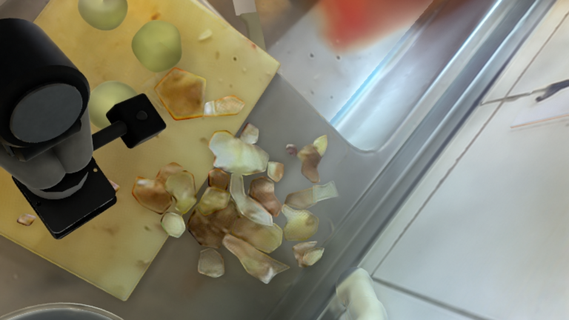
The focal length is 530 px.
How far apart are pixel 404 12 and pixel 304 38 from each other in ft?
0.793

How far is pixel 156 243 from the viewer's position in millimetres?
685

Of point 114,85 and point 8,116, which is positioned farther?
point 114,85

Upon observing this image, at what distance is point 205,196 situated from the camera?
0.694 meters

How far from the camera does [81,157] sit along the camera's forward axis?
1.406 feet

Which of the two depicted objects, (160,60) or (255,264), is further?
(255,264)

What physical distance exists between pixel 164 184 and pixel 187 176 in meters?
0.031

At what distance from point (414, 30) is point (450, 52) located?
282 mm

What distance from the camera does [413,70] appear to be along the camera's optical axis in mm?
981

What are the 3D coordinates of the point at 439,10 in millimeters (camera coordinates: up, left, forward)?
(327, -338, 1155)

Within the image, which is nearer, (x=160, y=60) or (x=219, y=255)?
(x=160, y=60)

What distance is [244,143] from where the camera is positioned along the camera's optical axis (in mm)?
716

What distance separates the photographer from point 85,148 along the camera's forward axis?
428mm

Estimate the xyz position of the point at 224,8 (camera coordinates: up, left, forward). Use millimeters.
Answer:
(291, 115, 1018)

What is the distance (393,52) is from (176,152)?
2.002 feet

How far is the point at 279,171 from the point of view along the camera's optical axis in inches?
29.30

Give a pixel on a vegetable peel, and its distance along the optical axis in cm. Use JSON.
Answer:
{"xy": [309, 166], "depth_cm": 76.4}

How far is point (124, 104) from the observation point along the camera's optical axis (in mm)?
502
